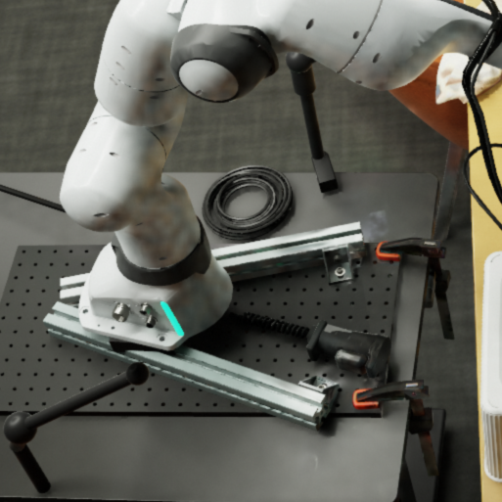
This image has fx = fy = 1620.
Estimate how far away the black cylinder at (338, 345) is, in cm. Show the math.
Actual size ≈ 12.1 cm
Opposite edges: (307, 336), (387, 359)
Size in the image = sqrt((387 - 307)^2 + (359 - 336)^2) = 83 px
Distance = focal length * actual size / size in the image = 1620 * 12.1 / 83 = 236.2 cm
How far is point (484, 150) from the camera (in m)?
1.875
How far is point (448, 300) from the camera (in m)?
3.358
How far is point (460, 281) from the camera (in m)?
3.387
